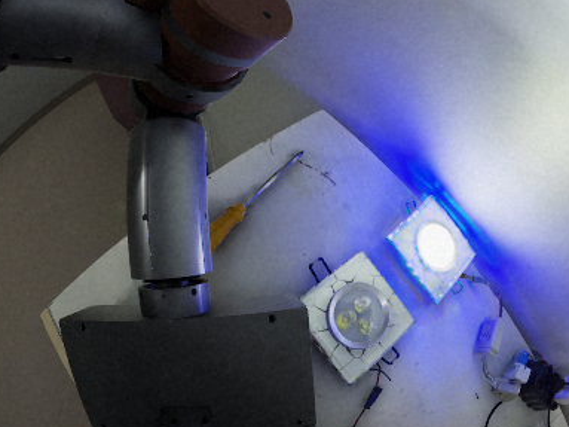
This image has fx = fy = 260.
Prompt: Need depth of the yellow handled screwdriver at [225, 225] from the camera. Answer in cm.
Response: The z-distance from the camera to the yellow handled screwdriver at [225, 225] is 22 centimetres.

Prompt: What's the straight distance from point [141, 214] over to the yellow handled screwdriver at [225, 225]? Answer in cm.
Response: The estimated distance from the yellow handled screwdriver at [225, 225] to point [141, 214] is 10 centimetres.

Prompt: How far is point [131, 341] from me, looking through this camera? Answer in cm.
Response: The camera is separated from point [131, 341] by 11 centimetres.

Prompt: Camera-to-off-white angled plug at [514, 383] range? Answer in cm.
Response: The off-white angled plug at [514, 383] has a depth from the camera of 16 centimetres.

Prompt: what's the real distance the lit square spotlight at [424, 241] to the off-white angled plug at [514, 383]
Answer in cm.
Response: The off-white angled plug at [514, 383] lies at a distance from the lit square spotlight at [424, 241] of about 20 centimetres.

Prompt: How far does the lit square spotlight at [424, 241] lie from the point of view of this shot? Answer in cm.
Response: In camera coordinates, the lit square spotlight at [424, 241] has a depth of 23 centimetres.

